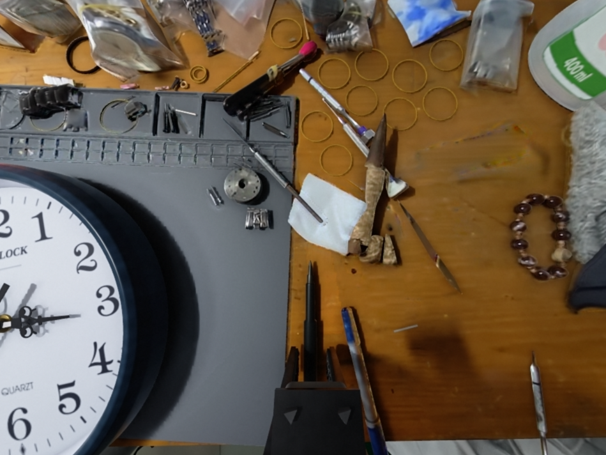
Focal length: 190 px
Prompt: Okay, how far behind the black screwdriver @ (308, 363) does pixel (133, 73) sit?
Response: roughly 1.3 inches

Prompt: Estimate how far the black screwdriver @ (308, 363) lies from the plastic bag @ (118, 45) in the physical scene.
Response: roughly 12.2 inches

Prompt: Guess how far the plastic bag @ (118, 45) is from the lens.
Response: roughly 6.7 inches

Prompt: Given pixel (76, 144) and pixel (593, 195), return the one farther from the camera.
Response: pixel (76, 144)

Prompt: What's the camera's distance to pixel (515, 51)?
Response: roughly 6.5 inches

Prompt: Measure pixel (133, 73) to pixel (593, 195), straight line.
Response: roughly 16.2 inches

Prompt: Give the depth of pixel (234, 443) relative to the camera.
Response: roughly 6.6 inches

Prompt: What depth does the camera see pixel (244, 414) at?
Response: roughly 6.6 inches

